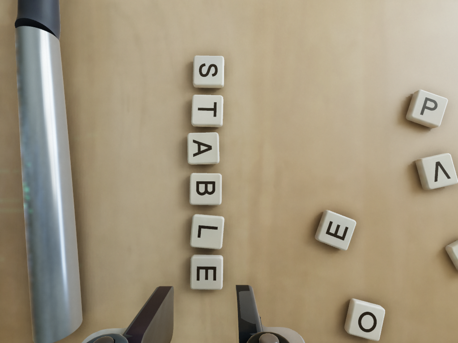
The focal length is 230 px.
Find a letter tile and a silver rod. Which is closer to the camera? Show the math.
Letter tile: pixel (200, 151), depth ≈ 13.8 cm
Silver rod: pixel (48, 108), depth ≈ 11.8 cm
Compare the depths: 11.8 < 13.8
Answer: silver rod
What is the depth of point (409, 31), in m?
0.147
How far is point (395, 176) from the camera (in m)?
0.142
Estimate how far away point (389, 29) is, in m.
0.147
